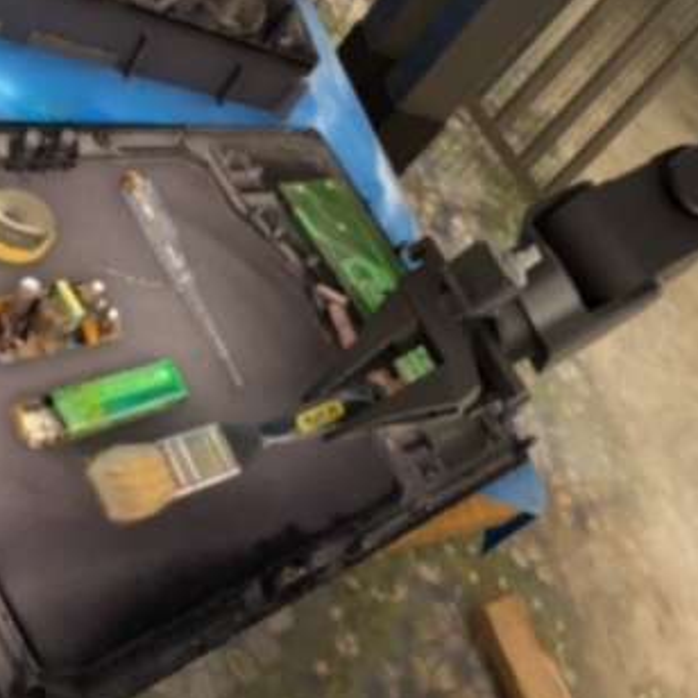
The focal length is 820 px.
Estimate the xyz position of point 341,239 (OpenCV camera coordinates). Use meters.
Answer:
(-0.003, -0.078, 0.586)

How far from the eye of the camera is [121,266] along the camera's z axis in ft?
1.58

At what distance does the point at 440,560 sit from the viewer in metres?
1.42

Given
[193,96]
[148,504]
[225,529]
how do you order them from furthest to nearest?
[193,96] > [225,529] > [148,504]

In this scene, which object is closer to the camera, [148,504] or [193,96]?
[148,504]

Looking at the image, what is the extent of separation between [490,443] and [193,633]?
0.27m

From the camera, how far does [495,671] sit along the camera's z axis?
4.363ft

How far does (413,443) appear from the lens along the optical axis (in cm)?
53.8

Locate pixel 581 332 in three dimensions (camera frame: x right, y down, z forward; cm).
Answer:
(12.0, -0.9, 41.0)

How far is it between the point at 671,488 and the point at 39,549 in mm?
1878

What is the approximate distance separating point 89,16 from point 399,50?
0.53 metres

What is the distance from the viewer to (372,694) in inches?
47.55

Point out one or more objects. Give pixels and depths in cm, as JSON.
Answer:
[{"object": "green lighter", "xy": [84, 413], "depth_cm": 40.2}, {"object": "short round container", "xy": [3, 209], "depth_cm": 42.7}, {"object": "small brown circuit board", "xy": [21, 316], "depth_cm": 40.6}, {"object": "clear screwdriver", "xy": [162, 243], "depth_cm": 48.8}, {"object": "timber block", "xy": [515, 647], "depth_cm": 134.2}, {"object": "paint brush", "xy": [128, 490], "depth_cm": 35.3}]

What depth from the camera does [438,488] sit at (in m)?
0.52

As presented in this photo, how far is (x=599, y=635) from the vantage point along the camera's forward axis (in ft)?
5.07

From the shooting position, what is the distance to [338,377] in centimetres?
43.2

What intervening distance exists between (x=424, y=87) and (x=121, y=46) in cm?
43.4

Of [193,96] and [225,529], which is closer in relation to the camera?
[225,529]
